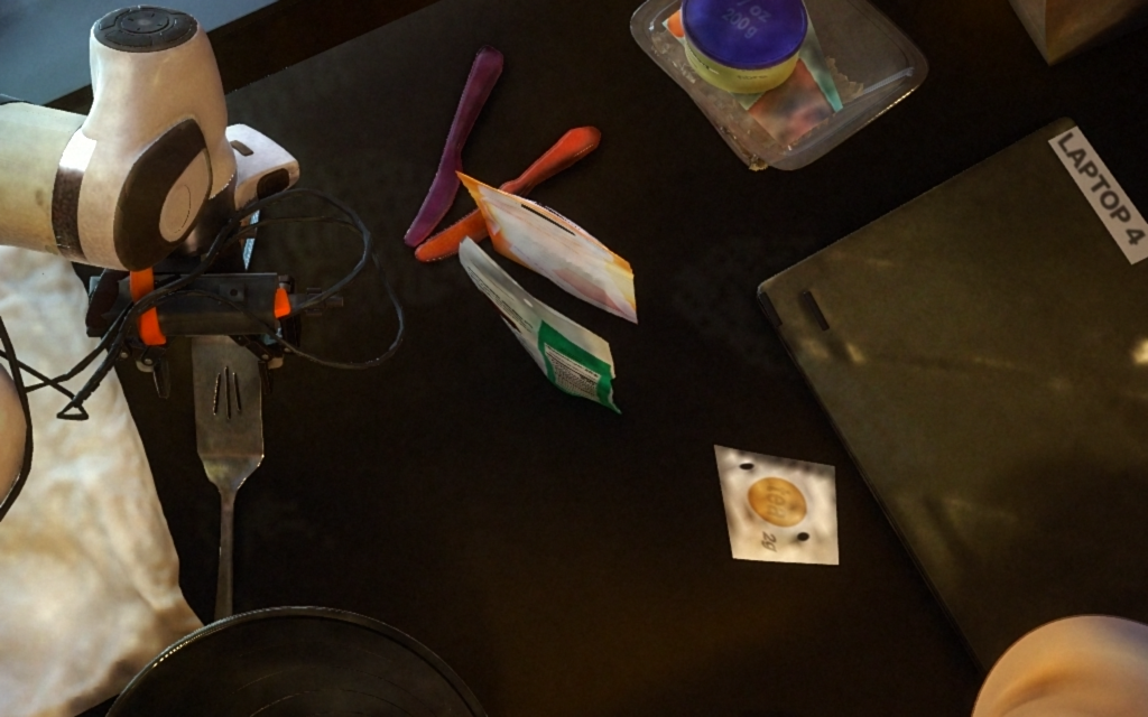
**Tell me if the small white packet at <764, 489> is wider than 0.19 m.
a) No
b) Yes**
a

